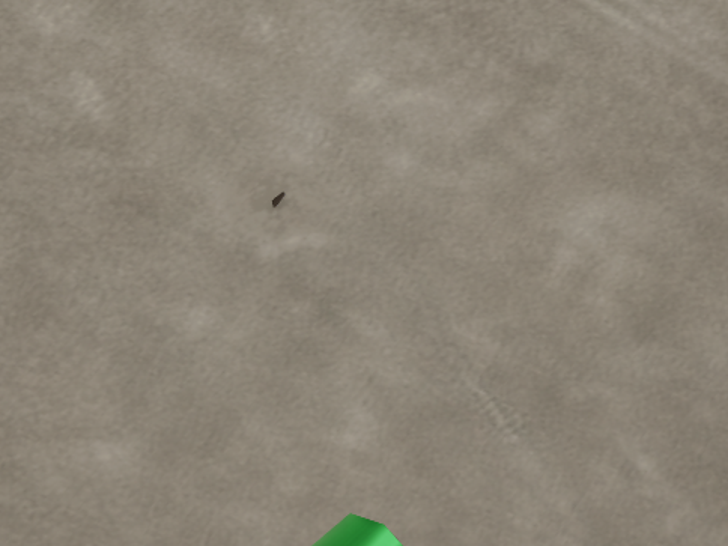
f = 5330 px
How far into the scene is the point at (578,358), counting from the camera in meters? about 1.032 meters
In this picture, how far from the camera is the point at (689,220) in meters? about 1.061 meters
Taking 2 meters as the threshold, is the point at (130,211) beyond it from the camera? nope
